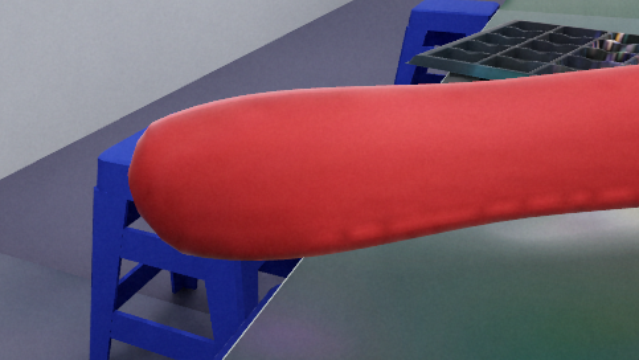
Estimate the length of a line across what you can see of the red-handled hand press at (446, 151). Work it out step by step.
Real span ≈ 1.5 cm
Edge pixels: (440, 83), (453, 230)
Apparent span = √((453 − 440)² + (230 − 83)²) = 148 px
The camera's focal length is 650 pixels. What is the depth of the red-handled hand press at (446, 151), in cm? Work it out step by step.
Depth = focal length × real span / apparent span = 650 × 1.5 / 148 = 6.6 cm
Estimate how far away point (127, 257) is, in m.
1.10
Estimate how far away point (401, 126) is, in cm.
6.4
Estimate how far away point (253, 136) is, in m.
0.06
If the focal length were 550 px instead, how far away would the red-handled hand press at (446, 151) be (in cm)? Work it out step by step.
Depth = focal length × real span / apparent span = 550 × 1.5 / 148 = 5.6 cm
